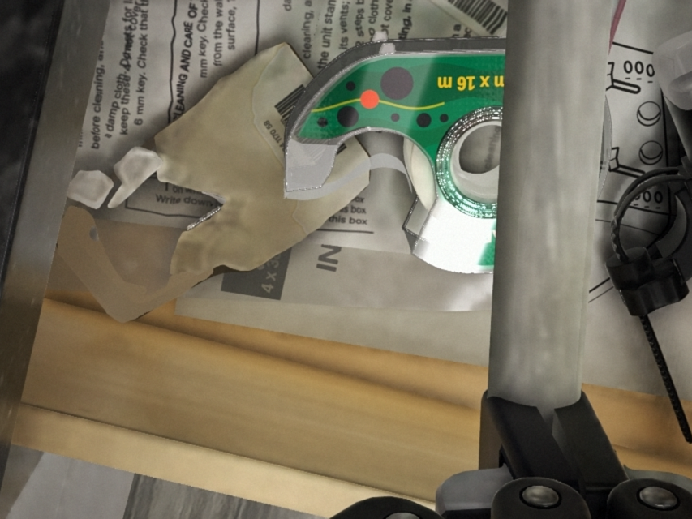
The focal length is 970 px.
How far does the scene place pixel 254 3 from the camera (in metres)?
0.30

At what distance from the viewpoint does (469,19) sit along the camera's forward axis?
0.979 feet

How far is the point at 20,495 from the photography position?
0.30 metres

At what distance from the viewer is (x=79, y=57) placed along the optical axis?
7.14 inches

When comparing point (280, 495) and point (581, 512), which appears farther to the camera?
point (280, 495)

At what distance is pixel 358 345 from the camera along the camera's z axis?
336 millimetres

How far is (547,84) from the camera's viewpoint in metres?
0.14

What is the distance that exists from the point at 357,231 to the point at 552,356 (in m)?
0.17

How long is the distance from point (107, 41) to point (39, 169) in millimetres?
143

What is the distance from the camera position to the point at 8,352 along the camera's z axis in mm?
191

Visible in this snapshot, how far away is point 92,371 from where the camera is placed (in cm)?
28.5

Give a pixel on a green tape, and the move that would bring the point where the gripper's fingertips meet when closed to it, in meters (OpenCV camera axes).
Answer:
[461,203], offset (0.003, -0.048, 0.125)

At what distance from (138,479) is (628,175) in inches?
36.03

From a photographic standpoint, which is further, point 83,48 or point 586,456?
point 83,48

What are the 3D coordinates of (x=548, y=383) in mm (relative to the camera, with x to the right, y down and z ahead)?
(32, 20, 154)

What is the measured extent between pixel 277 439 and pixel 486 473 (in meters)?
0.14

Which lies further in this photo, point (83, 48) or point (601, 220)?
point (601, 220)

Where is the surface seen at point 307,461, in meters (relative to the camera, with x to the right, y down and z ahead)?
(-0.011, 0.056, 0.269)
